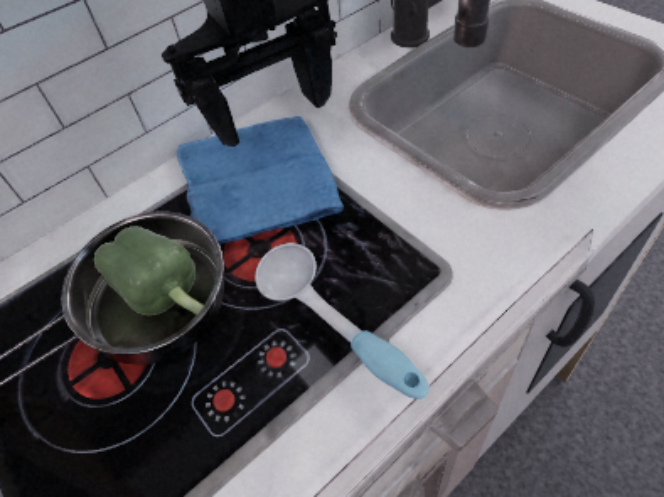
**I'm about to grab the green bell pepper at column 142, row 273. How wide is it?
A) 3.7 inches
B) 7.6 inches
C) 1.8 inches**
C)

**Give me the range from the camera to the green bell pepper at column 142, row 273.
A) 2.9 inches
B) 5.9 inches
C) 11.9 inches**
C)

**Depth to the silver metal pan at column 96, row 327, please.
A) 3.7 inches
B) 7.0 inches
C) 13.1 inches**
C)

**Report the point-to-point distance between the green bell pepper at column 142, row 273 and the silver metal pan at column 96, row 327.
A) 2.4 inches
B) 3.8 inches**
A)

